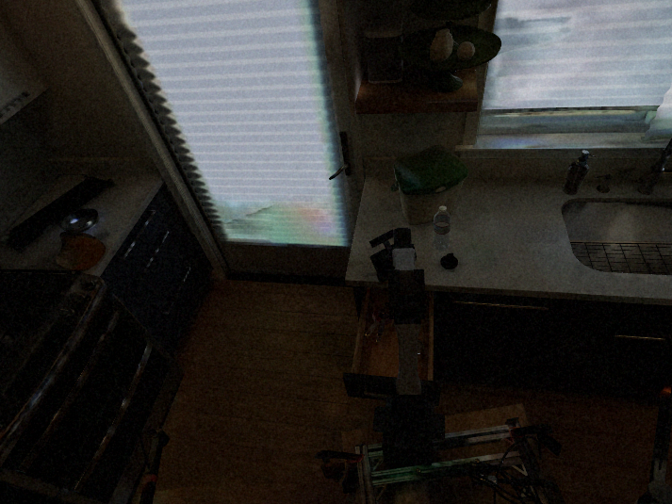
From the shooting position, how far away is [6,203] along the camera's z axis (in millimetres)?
1981

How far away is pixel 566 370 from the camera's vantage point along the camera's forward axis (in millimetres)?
1746

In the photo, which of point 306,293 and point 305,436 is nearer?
point 305,436

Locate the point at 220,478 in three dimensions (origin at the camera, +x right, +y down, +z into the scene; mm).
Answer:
(-566, 1108, 1943)

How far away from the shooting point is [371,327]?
4.807 ft

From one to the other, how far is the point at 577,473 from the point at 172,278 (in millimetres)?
2257

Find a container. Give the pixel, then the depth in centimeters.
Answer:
(436, 178), 148.9 centimeters

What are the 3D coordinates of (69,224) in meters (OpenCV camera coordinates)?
(-1.278, -0.130, 1.931)

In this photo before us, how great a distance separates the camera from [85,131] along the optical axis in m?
2.05

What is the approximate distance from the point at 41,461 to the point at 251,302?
1.37m

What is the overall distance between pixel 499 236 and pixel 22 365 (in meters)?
1.80

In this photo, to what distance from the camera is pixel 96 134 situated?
205.3cm

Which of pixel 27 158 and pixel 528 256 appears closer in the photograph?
pixel 528 256

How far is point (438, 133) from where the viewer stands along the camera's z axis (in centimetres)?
168.7

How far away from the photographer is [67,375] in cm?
152.5

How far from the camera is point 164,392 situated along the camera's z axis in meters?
2.12

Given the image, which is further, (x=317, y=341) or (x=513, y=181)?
(x=317, y=341)

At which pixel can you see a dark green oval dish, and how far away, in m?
(432, 8), 1.154 m

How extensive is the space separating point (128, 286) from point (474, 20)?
1858 mm

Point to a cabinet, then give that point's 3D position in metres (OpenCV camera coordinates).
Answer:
(479, 336), at (0.606, 0.359, 1.659)

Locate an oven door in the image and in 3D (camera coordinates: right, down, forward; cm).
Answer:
[111,453], at (-98.2, 88.5, 175.2)
